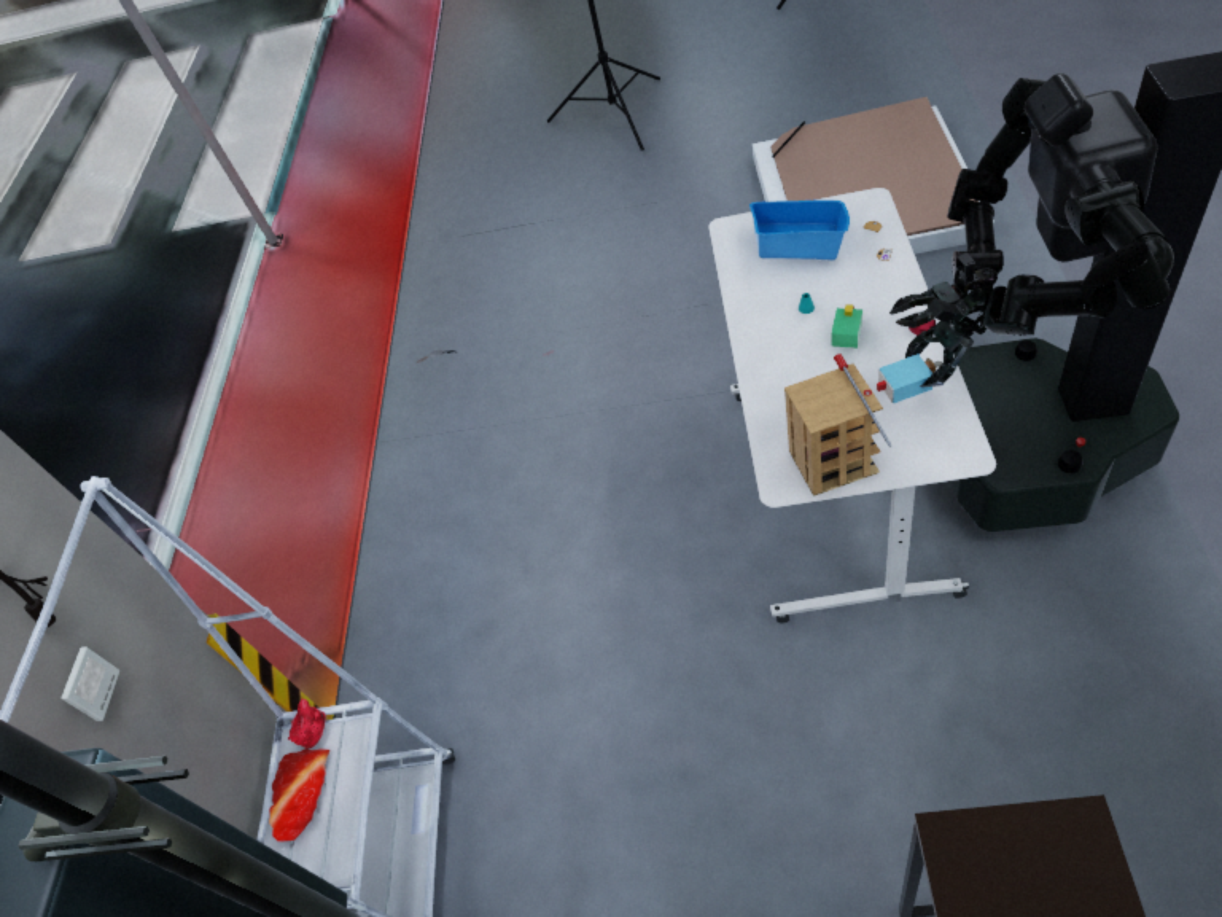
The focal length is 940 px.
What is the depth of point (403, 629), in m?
3.349
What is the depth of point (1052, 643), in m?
2.853
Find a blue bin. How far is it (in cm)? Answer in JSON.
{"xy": [785, 241], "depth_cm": 290.1}
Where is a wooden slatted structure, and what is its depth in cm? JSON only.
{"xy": [829, 419], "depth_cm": 222.1}
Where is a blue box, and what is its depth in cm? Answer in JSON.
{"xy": [893, 384], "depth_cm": 227.8}
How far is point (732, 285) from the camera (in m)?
2.943
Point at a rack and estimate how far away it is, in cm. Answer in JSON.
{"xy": [361, 825], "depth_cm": 243.8}
